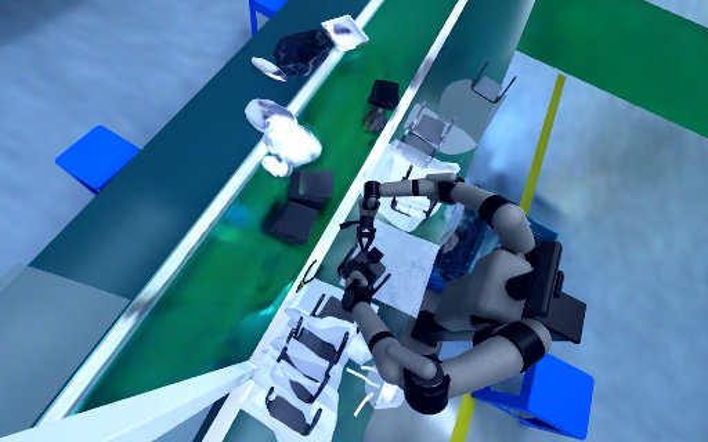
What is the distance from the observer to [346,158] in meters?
1.43

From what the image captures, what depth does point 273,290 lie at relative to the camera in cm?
117.1

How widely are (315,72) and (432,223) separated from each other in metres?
0.99

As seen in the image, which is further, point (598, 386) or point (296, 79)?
point (598, 386)

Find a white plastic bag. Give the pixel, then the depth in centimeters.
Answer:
[289, 141], 134.9 centimeters

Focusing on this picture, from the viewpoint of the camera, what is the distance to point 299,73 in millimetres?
1564

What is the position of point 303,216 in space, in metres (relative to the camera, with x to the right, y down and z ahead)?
(-0.210, -0.020, 1.263)

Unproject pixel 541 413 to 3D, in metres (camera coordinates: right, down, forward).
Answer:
(0.846, 0.871, 1.372)

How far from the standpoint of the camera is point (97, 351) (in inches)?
40.06

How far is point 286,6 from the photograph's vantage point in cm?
174.8

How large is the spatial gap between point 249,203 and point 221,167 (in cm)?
20.9

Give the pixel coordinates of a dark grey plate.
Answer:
(296, 224)

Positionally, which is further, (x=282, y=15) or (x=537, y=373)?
(x=282, y=15)

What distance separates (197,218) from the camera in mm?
1226

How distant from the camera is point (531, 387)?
55.64 inches

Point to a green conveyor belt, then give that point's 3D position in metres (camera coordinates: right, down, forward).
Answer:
(174, 332), at (-0.635, 0.394, 1.077)

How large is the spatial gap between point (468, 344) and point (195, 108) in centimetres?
200.9

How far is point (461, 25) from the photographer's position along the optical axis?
1882 mm

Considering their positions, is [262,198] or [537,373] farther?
[537,373]

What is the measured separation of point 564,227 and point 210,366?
8.180 ft

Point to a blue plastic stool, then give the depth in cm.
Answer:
[564, 409], 139.1 cm
